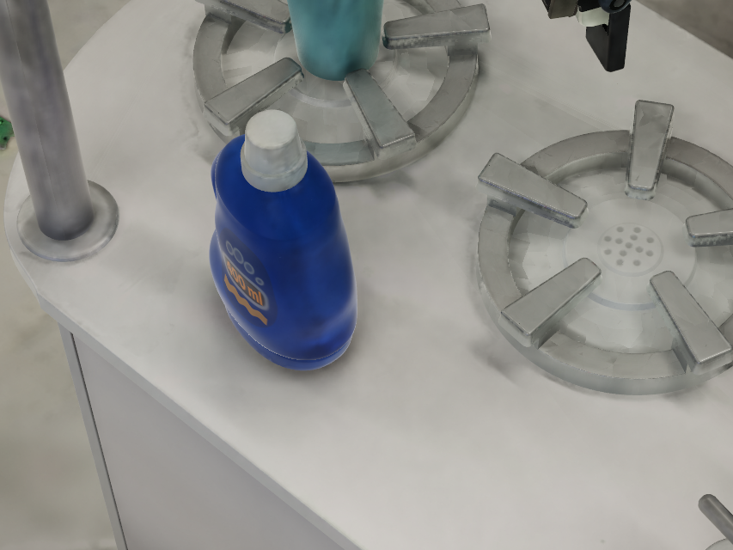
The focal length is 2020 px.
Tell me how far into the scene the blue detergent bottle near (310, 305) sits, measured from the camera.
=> 0.799 m
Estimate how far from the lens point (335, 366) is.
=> 0.846 m
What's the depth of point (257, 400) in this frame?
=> 0.837 m
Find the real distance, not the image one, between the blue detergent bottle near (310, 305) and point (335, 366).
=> 0.055 m
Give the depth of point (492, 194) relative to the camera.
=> 0.870 m
